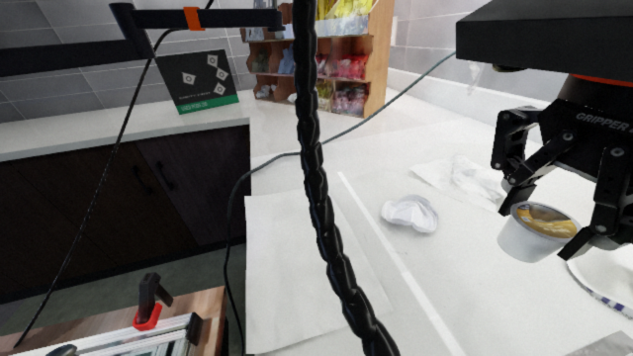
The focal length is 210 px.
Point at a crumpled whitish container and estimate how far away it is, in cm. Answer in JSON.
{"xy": [422, 218], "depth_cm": 37.4}
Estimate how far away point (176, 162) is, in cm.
100.5
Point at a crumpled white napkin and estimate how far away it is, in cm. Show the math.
Position in the image: (453, 178)
Edges: (431, 161), (502, 196)
Apparent span = √((502 − 431)² + (196 − 161)²) = 79 px
Real span ≈ 16.8 cm
Distance from the camera = focal length × real span / apparent span = 210 × 16.8 / 79 = 44.7 cm
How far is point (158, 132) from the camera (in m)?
0.91
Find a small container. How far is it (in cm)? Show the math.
Position in the image: (515, 238)
Edges: (525, 261), (551, 206)
Apparent span = √((551 − 525)² + (261 − 206)²) = 61 px
Real span ≈ 5.9 cm
Distance from the camera = focal length × real span / apparent span = 210 × 5.9 / 61 = 20.3 cm
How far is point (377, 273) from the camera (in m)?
0.30
